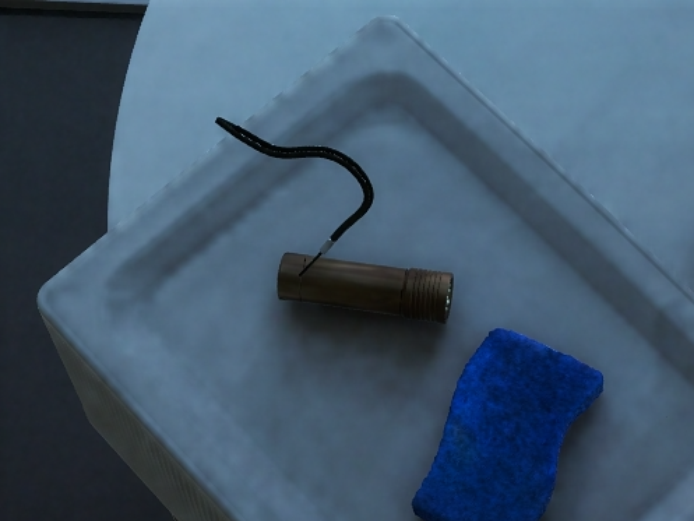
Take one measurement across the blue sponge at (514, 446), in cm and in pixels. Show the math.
Actual size ≈ 6.3 cm
Edges: (448, 415), (556, 467)
Apparent size = √((556 − 448)² + (467 − 415)²) = 120 px
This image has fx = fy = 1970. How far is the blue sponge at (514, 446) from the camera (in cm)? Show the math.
Distance from the camera = focal length × actual size / apparent size = 1970 × 6.3 / 120 = 103.4 cm
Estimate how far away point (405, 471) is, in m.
1.03
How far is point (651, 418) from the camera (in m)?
1.03
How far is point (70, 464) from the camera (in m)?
1.99
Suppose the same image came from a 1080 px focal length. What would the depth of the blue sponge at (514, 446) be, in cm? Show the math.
Distance from the camera = focal length × actual size / apparent size = 1080 × 6.3 / 120 = 56.7 cm
